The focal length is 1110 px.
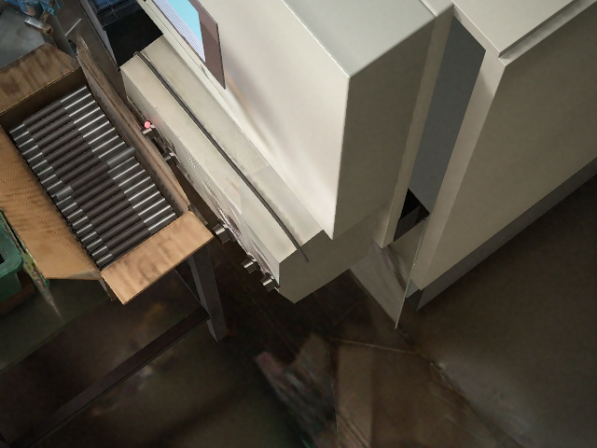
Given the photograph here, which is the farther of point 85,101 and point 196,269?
point 196,269

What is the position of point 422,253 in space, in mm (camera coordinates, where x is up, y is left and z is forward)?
(-40, -168, 1518)

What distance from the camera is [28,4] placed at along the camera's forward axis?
1.49 metres

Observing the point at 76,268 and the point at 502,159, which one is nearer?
the point at 502,159

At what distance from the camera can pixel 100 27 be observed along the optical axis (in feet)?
8.04

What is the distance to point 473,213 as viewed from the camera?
142.0 cm

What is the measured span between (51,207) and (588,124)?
733 mm

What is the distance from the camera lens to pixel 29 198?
5.037 feet

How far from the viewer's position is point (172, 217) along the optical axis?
1568 millimetres

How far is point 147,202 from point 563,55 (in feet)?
2.29

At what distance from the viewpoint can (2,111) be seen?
1593mm

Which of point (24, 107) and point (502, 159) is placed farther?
point (24, 107)

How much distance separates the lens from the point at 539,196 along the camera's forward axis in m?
1.65

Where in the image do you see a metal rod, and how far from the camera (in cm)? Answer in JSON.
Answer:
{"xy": [105, 134], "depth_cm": 160.9}

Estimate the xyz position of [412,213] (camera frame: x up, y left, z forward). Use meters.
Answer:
(0.015, -0.157, 1.530)

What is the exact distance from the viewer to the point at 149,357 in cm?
208.5

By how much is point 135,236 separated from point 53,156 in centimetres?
17.3

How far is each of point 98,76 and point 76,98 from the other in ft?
0.32
